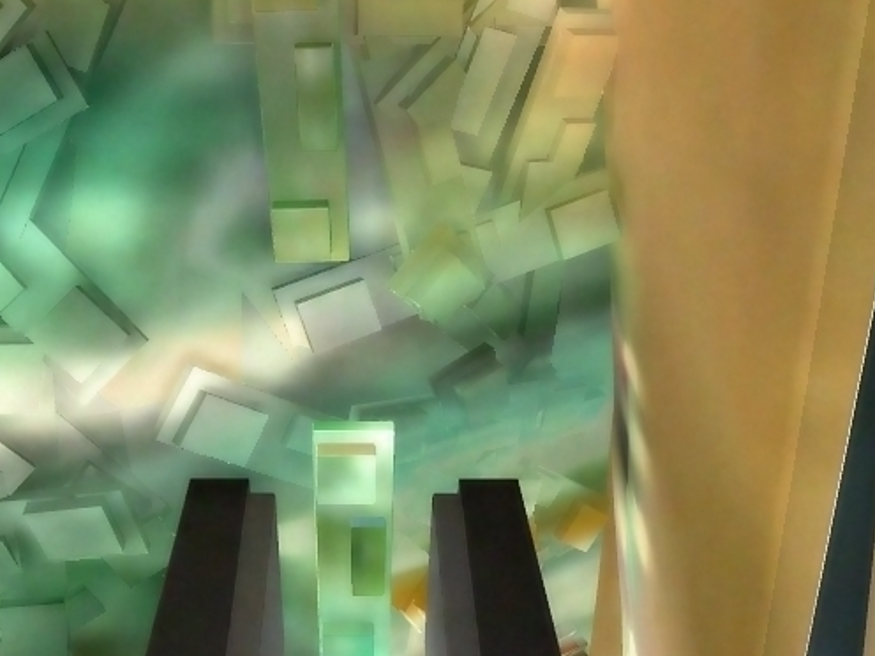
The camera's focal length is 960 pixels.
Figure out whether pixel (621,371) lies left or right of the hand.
Right.
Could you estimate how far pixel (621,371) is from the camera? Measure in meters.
0.134 m.
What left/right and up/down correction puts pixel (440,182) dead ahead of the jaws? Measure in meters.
Right: 0.010 m and up: 0.042 m.
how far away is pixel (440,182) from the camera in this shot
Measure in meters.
0.109 m.
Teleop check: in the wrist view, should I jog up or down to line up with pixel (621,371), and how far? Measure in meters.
Up: 0.007 m.
